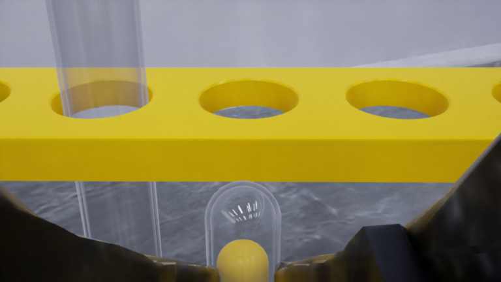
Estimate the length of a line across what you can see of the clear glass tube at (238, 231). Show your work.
Physical span: about 1.1 cm
Opposite edges: (205, 231), (281, 231)
Span in the image = 281 - 205 = 76 px
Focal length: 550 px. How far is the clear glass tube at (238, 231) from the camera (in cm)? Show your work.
Distance from the camera = focal length * physical span / span in the image = 550 * 1.1 / 76 = 8.0 cm
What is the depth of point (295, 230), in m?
0.230
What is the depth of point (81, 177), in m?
0.107
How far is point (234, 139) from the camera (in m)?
0.103
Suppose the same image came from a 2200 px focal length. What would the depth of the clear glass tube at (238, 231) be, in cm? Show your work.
Distance from the camera = focal length * physical span / span in the image = 2200 * 1.1 / 76 = 31.8 cm
